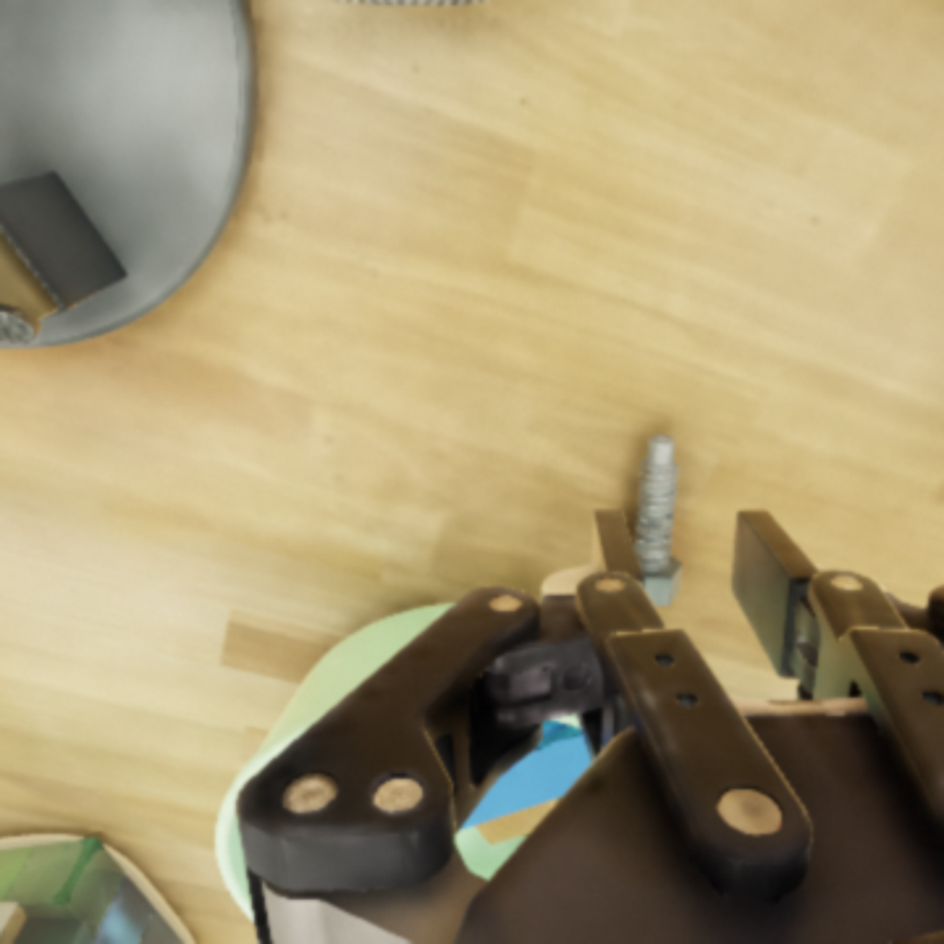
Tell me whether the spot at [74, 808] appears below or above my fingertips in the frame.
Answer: below
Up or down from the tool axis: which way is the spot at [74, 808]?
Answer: down
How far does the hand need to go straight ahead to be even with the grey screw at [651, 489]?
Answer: 4 centimeters
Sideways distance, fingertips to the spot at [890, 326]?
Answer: 6 centimeters to the right
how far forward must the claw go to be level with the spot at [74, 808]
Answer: 8 centimeters
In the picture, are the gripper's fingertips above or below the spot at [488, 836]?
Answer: above
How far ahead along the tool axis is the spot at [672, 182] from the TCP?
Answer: 3 centimeters
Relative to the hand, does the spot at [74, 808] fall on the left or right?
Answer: left
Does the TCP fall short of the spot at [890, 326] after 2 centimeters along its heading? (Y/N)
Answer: Y
